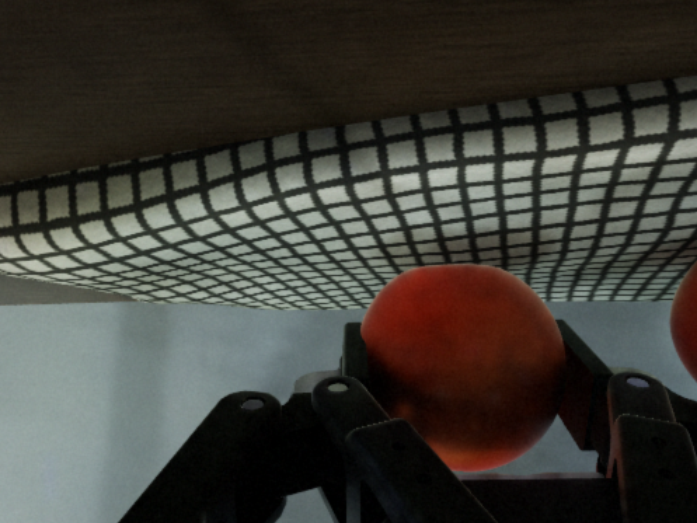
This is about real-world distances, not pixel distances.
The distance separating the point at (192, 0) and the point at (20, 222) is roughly 9.3 cm.
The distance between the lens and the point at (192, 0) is 9.5 cm.
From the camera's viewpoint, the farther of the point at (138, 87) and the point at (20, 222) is the point at (20, 222).
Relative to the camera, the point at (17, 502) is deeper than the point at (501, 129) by 22.3 cm.
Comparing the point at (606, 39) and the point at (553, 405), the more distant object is the point at (553, 405).
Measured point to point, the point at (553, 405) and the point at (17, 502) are 35.6 cm apart.
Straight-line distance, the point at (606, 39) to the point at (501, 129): 2.7 cm.
